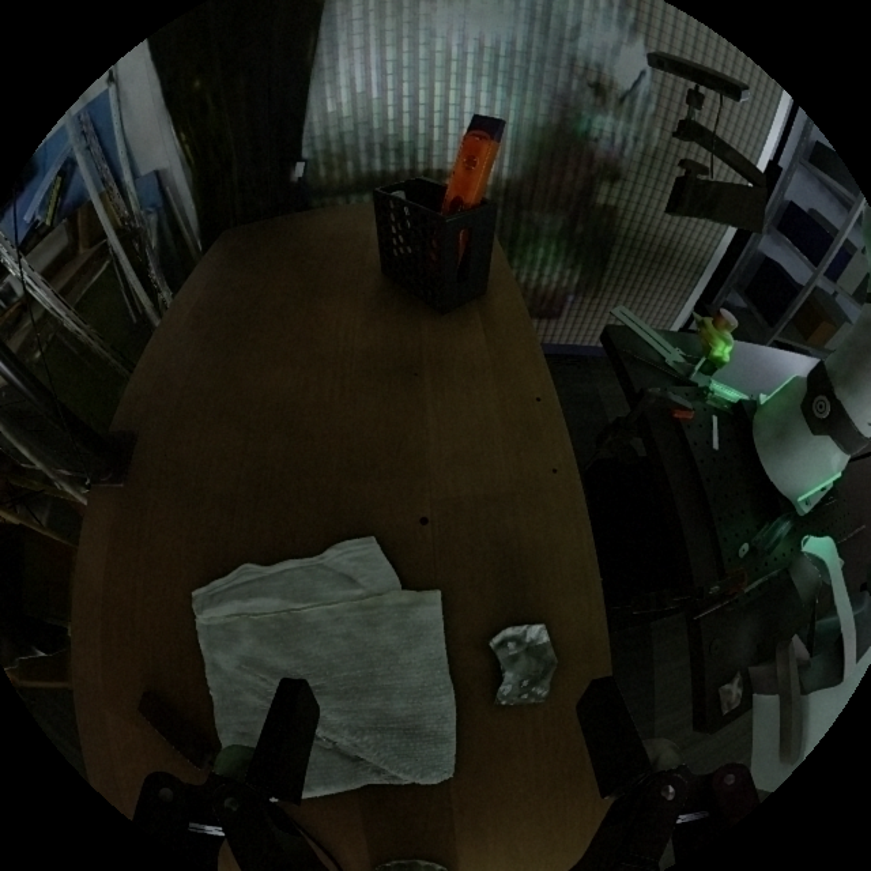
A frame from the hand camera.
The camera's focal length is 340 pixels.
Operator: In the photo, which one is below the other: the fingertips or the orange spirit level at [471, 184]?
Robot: The fingertips appear below the orange spirit level at [471, 184] in the photo.
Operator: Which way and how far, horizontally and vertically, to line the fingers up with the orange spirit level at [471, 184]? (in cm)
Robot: 4 cm right and 26 cm up should do it.
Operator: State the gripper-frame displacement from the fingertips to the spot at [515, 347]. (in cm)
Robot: 9 cm right, 8 cm up and 33 cm forward, gripper frame.
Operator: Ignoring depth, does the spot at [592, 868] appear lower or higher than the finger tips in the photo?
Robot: The spot at [592, 868] is lower in the photo.
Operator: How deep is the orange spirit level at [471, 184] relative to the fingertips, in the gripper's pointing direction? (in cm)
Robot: About 31 cm along the axis.
